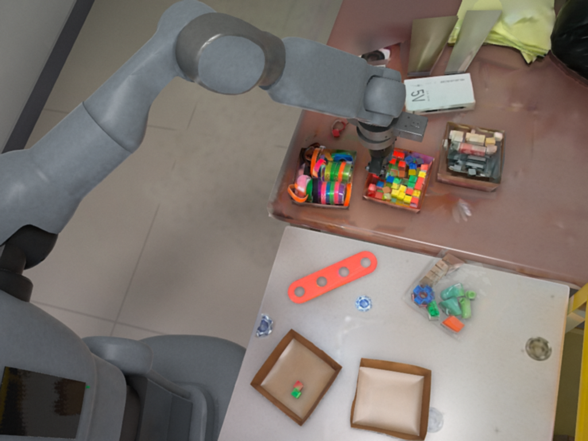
Q: I'd like to know the distance between pixel column 287, row 384 and the olive flat package at column 428, row 36. Report lengths in m. Roughly is fine.
A: About 0.9 meters
Q: I'd like to know the distance between pixel column 483, row 143 and the grey rectangular slab at column 477, row 24. Report lengths in m. Roughly is fine.
A: About 0.3 meters
Q: I'd like to know the distance between pixel column 360, row 404 and pixel column 321, row 177. Report lengths in m. Roughly is fine.
A: About 0.5 meters
Q: I'd like to know the distance between pixel column 321, row 185 and the brown cardboard tray at column 287, row 368. Report lengths in m. Roughly is fine.
A: About 0.4 meters
Q: I'd like to know the distance between pixel column 10, row 193 and pixel column 444, row 23. Report lengths in m. Roughly is fine.
A: About 1.1 meters
